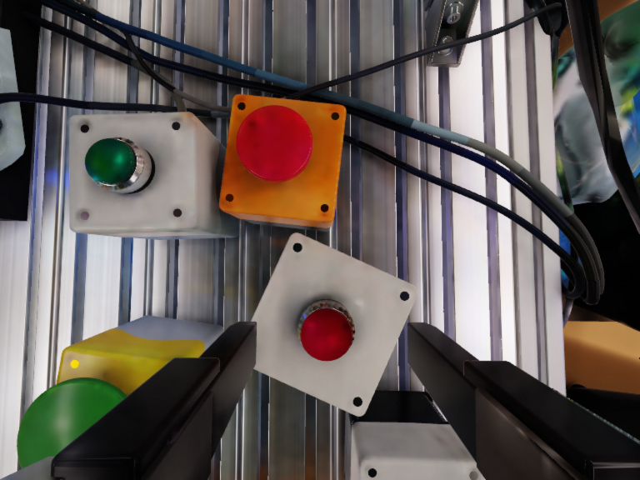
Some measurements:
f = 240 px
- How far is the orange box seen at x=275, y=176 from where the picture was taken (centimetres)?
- Roughly 12.1 cm.
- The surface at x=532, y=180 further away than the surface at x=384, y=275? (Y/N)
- Y
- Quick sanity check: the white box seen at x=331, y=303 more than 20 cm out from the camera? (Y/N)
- N
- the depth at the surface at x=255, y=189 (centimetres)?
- I'd estimate 14.3 cm.
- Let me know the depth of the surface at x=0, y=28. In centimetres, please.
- 18.9 cm, roughly.
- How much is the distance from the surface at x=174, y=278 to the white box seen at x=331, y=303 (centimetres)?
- Around 17.1 cm, point to point.
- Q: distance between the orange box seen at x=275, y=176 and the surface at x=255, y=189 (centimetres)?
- They're about 2.7 cm apart.
